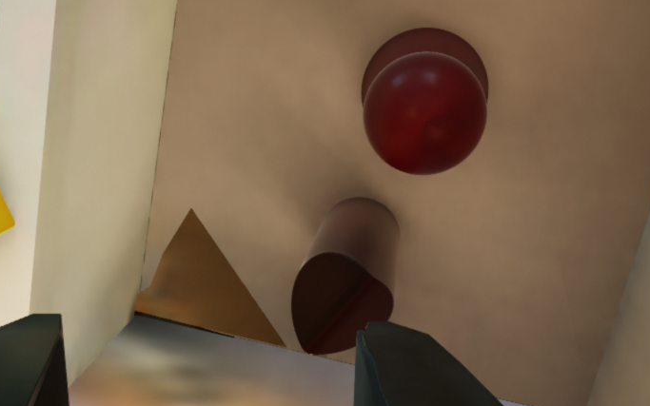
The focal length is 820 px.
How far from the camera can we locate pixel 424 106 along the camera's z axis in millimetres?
194

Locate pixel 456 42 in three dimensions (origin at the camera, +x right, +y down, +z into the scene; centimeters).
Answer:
(3.9, -4.8, 25.2)

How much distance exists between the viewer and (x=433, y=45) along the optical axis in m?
0.24

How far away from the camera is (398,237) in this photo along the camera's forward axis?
262mm

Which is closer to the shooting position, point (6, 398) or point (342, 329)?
point (6, 398)

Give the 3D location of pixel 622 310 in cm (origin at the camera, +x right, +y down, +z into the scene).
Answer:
(9.5, 3.5, 26.8)

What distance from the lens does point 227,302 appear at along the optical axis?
28.8 centimetres

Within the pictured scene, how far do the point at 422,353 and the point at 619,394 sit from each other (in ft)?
0.53

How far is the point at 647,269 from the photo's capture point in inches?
10.02

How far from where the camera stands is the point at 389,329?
0.410ft

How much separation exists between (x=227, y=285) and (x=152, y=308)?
3.0cm

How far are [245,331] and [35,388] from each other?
188 mm

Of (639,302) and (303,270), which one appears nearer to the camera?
(303,270)

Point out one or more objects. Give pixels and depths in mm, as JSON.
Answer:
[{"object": "dark red toy", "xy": [434, 126], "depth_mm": 195}, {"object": "dark red cylinder", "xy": [342, 302], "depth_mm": 204}]

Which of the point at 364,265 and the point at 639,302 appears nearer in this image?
the point at 364,265

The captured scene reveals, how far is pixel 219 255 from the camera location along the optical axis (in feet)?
0.93

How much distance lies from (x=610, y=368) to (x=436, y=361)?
174mm

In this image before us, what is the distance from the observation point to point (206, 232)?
28.3cm
